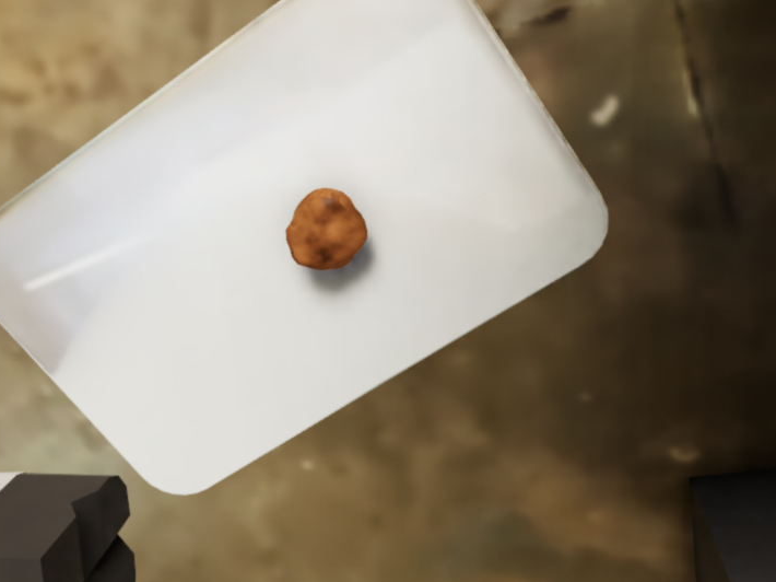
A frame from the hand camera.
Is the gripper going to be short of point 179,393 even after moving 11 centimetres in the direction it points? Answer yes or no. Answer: Yes
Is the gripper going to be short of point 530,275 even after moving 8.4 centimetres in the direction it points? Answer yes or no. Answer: Yes
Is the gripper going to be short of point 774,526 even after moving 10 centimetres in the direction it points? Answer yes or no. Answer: Yes
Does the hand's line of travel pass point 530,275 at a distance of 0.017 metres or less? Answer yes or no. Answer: No
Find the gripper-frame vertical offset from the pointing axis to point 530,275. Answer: 2.7 centimetres down
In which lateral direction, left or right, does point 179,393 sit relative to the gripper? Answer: Left
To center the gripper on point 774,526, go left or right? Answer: Right
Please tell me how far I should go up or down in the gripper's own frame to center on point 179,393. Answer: 7.3 centimetres down
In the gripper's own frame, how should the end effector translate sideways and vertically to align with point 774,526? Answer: 12.2 centimetres right, 14.1 centimetres down
